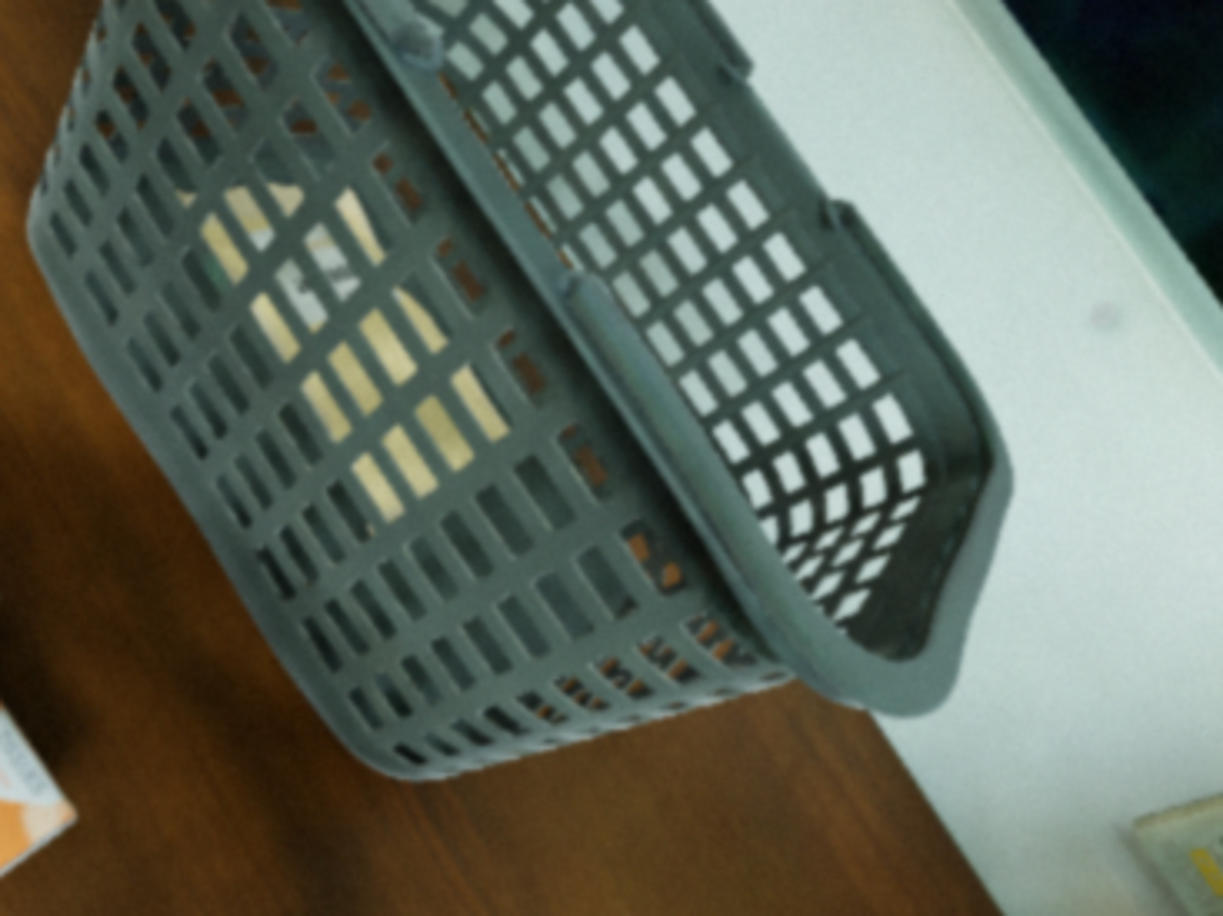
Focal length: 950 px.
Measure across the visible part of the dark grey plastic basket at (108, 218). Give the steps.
Real span ≈ 36.0 cm
Edges: (170, 482), (752, 74)
Span in pixels = √((752 - 170)² + (482 - 74)²) = 711 px
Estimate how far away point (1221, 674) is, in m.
0.67
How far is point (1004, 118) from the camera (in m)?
0.65
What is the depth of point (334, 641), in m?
0.40
